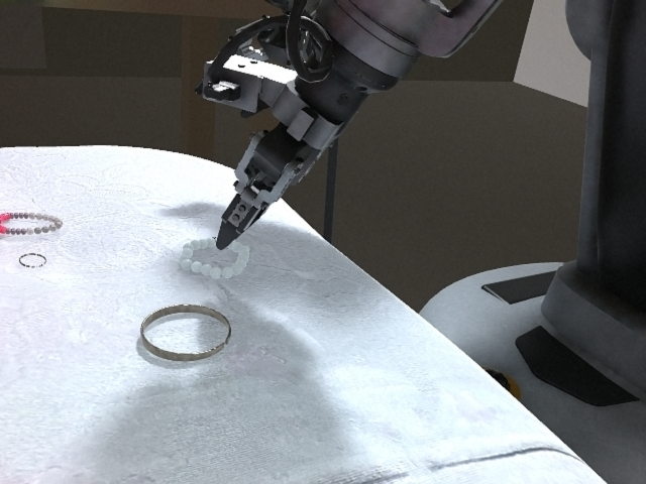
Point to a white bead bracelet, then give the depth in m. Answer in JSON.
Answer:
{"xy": [188, 263], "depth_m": 0.527}

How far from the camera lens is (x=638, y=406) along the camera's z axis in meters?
0.696

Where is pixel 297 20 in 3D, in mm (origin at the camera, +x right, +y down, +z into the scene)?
(-14, -116, 317)

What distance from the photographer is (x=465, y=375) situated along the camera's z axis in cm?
45.7

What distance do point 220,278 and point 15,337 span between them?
0.549ft

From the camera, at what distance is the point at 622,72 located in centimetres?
60.2

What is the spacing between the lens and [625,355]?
723 mm

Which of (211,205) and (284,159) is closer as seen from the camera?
(284,159)

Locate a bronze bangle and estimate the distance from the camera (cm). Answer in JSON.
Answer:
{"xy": [157, 315], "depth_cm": 45.6}

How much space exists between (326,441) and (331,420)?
0.018 metres

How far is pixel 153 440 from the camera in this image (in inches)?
13.79

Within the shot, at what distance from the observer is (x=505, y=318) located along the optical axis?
0.838 m

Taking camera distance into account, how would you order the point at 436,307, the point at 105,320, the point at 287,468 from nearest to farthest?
the point at 287,468 < the point at 105,320 < the point at 436,307

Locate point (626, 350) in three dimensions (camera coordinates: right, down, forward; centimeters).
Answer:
(36.2, 13.0, 72.1)

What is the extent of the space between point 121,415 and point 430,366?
0.222 metres

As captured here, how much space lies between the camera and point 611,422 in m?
0.669

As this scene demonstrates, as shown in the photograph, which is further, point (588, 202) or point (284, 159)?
point (588, 202)

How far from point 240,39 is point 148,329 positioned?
217 mm

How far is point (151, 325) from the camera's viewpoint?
45.2cm
